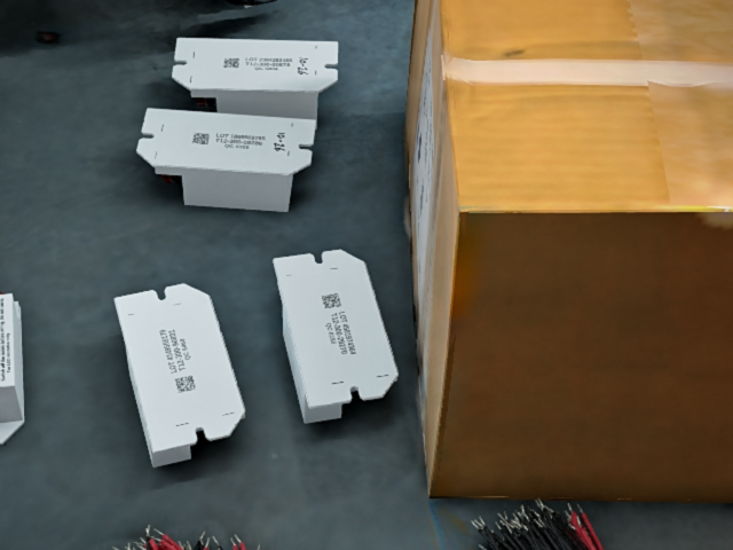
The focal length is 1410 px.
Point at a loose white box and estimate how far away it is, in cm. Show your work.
Position in the image: (349, 319)
Endpoints: (285, 343), (382, 320)
Apparent span = √((382 - 285)² + (343 - 320)²) = 100 px
Real span ≈ 4.5 cm
Depth = focal length · real span / apparent span = 1410 · 4.5 / 100 = 63.5 cm
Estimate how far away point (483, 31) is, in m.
0.522
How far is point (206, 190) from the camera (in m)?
0.671
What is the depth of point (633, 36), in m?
0.521
